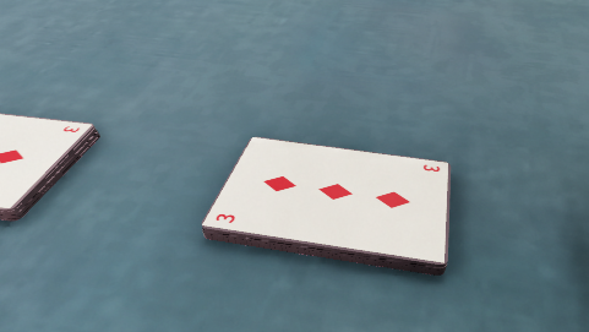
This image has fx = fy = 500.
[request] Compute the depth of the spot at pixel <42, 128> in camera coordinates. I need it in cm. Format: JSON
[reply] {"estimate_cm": 24}
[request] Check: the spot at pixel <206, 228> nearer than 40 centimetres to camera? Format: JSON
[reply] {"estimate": true}
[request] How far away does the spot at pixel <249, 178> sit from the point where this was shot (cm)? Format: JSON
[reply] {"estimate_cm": 21}
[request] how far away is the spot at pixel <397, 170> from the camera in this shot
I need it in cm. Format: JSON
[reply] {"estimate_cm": 21}
